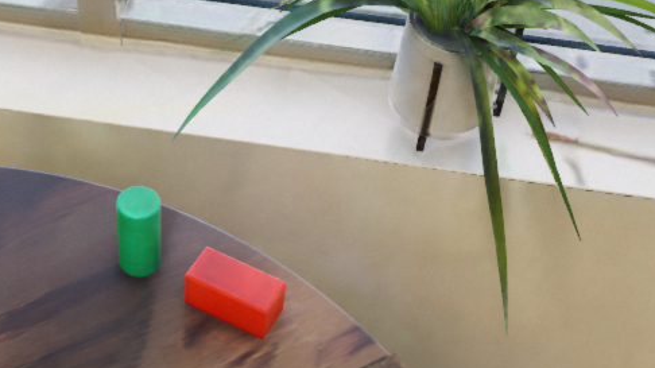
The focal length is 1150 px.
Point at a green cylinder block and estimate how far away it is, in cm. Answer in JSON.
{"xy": [134, 243], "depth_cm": 74.7}
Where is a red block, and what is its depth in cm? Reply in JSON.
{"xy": [217, 281], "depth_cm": 73.8}
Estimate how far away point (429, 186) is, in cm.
115.0
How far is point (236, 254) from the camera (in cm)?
79.2
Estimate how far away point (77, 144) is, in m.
1.191
